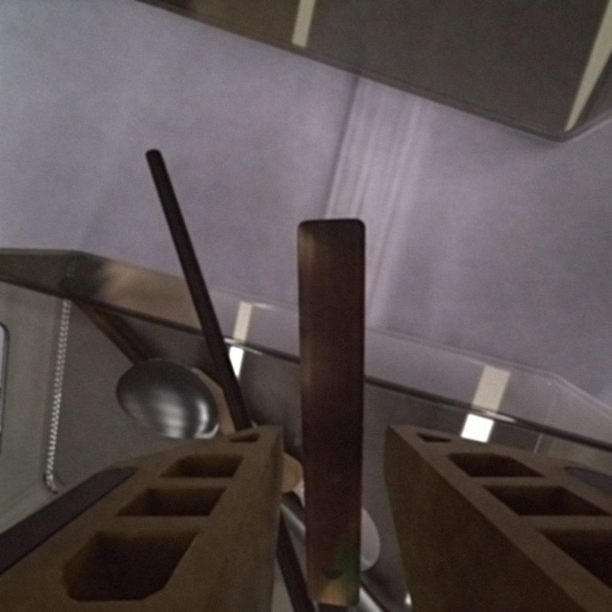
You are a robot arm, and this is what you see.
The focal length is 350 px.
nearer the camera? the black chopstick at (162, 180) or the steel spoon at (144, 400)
black chopstick
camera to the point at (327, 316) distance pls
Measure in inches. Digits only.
3.2
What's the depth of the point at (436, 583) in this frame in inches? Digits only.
2.1
